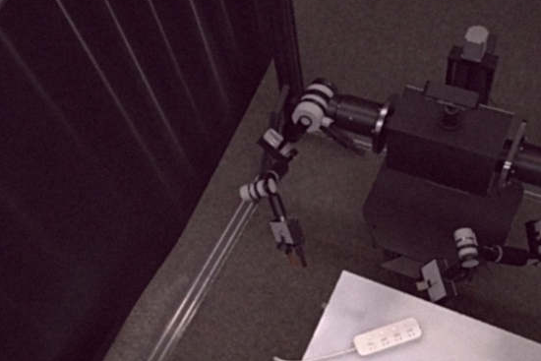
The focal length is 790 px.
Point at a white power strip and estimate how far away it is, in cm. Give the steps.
Pixel: (369, 342)
Opposite edges: (351, 350), (421, 326)
Apparent span = sqrt((421 - 351)^2 + (350 - 326)^2) = 74 px
Actual span ≈ 23.2 cm
Depth = focal length * actual span / apparent span = 790 * 23.2 / 74 = 247.7 cm
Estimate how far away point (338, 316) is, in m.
2.560
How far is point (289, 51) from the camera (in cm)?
311.0
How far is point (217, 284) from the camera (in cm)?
340.3
